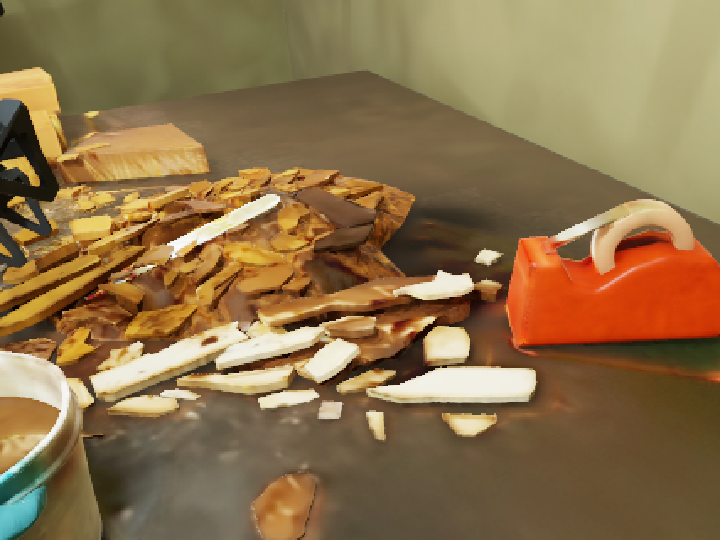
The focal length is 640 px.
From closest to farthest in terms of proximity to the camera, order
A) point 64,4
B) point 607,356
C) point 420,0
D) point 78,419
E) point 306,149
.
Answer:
1. point 78,419
2. point 607,356
3. point 306,149
4. point 420,0
5. point 64,4

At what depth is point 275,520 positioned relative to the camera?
0.441 metres

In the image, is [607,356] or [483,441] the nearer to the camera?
[483,441]

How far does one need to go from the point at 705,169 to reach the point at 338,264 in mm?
530

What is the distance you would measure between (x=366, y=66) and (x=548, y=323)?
153.1cm

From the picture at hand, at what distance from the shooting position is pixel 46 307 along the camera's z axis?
0.672m

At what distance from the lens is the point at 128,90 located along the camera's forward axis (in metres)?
2.613

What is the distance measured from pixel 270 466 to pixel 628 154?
0.765 meters

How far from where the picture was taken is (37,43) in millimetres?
2436

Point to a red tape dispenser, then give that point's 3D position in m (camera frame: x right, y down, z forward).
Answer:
[589, 301], at (0.203, 0.028, 0.566)

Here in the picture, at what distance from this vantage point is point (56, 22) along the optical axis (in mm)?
2429

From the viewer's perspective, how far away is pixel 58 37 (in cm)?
245.2

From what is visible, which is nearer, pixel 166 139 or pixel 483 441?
pixel 483 441

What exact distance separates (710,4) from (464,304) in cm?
51.4

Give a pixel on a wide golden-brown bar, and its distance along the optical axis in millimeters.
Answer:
(26,292), 718 millimeters

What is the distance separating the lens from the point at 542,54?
44.42 inches

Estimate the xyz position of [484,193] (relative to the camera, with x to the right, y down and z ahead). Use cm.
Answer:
(18.0, -11.1, 92.5)

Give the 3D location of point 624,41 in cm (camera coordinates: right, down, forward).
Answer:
(38.9, -33.6, 93.6)

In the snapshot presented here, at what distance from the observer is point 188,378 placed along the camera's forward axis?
0.581 m
